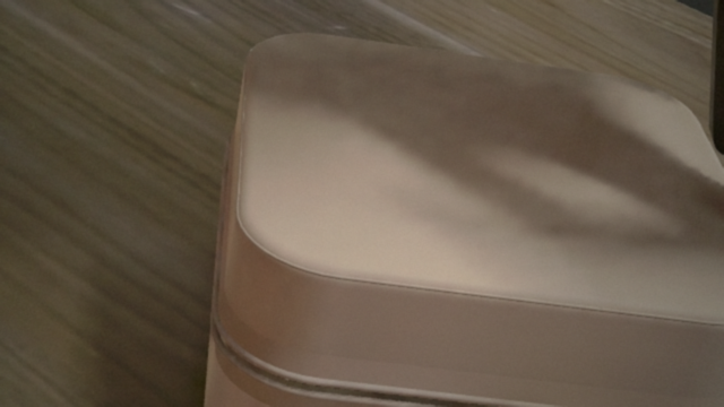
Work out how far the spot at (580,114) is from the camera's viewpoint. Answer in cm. 31.1
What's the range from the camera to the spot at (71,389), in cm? 29.0
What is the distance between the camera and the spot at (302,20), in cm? 46.3
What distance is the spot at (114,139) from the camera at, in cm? 37.8
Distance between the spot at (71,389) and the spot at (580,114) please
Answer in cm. 11.5
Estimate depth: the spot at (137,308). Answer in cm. 31.7
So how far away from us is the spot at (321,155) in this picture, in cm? 27.6
